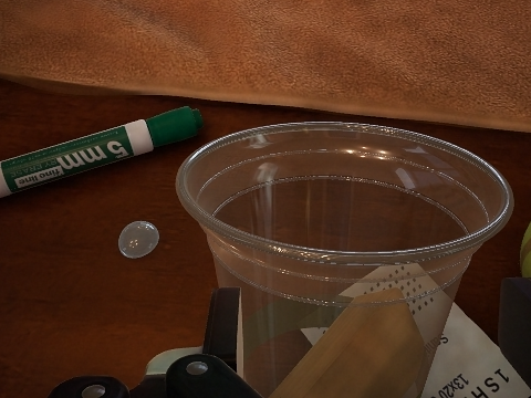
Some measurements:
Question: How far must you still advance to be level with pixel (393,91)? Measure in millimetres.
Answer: About 182 mm, forward only.

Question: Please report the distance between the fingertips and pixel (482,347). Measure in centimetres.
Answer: About 11.0 cm.

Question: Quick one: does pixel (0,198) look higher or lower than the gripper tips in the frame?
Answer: Pixel (0,198) is higher in the frame.

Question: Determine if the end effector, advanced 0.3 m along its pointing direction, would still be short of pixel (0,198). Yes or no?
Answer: no

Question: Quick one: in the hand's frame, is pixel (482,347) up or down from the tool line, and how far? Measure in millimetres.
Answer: Move the gripper 55 mm down.

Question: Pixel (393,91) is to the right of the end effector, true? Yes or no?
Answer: yes

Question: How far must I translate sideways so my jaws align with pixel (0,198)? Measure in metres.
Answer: Roughly 0.161 m left for pixel (0,198).

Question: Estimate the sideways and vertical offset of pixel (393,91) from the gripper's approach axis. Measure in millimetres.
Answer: It's 48 mm right and 42 mm up.

